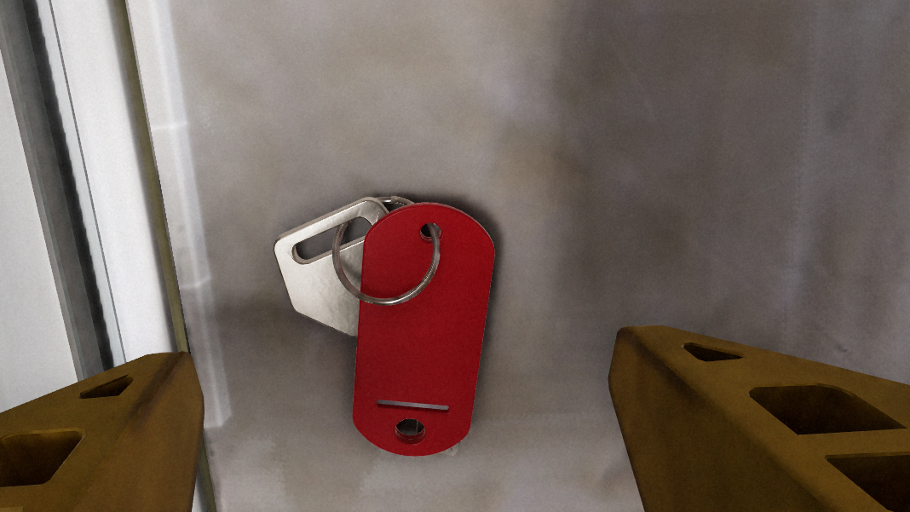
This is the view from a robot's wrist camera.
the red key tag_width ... 3.3 centimeters
